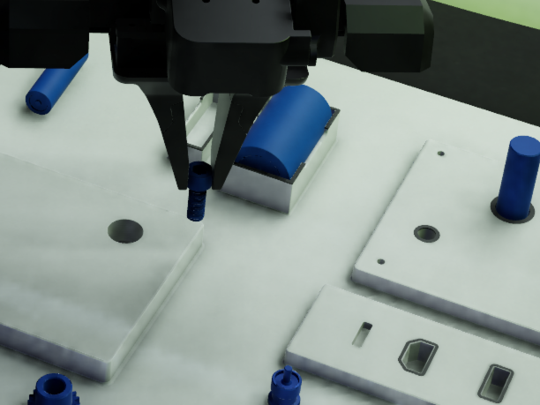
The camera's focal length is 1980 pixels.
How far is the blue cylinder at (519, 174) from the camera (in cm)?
101.3
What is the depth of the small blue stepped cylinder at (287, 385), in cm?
85.8
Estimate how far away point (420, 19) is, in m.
0.84
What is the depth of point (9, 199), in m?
0.94
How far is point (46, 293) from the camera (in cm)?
89.7
